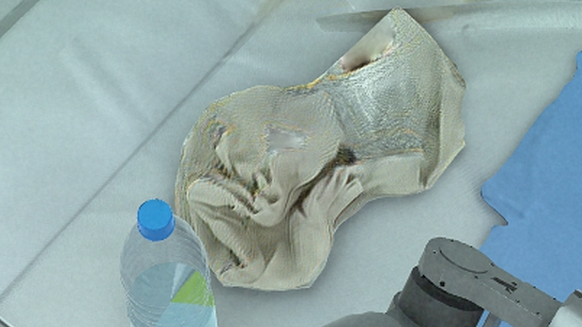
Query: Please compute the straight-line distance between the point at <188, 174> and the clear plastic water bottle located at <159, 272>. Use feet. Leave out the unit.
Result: 1.0
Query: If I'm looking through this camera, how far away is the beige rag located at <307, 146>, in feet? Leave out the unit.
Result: 9.1
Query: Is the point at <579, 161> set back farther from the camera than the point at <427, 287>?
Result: yes
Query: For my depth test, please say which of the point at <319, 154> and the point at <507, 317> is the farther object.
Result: point at <319, 154>
